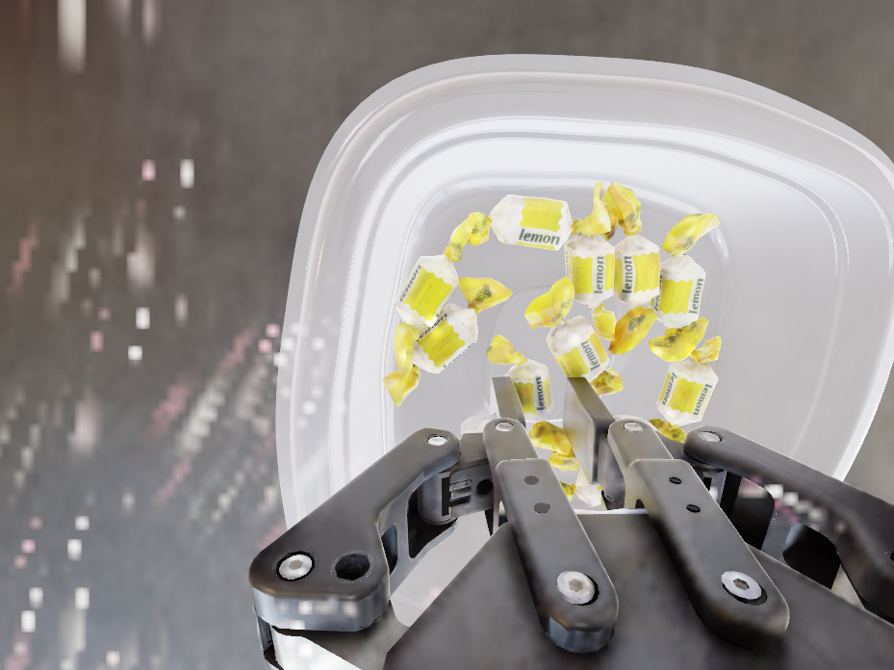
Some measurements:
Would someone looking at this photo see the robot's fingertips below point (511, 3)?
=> Yes.
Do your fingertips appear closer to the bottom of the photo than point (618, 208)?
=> Yes.
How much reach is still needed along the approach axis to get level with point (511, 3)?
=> Around 0.010m.
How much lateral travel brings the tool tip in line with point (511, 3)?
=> 0.013m to the left.
